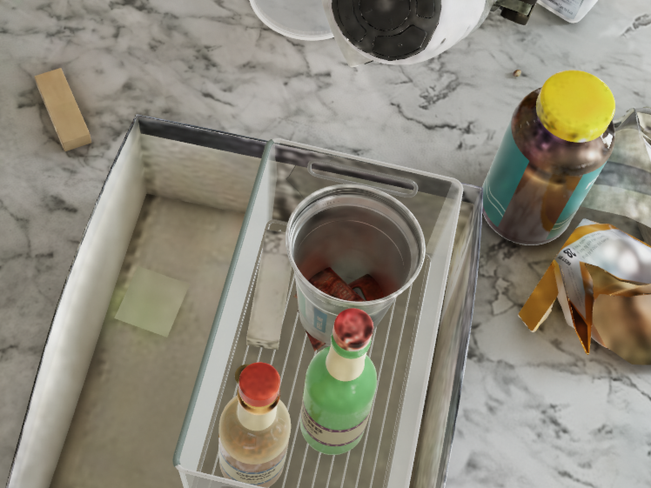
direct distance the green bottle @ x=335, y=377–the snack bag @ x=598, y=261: 247 millimeters
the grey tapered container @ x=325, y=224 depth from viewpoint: 779 millimeters
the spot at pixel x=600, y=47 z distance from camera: 991 millimeters
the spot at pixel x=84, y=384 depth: 794 millimeters
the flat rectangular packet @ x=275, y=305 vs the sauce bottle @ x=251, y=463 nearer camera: the sauce bottle
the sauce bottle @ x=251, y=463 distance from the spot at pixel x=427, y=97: 406 millimeters
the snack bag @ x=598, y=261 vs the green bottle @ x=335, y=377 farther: the snack bag
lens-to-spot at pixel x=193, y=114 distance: 919 millimeters
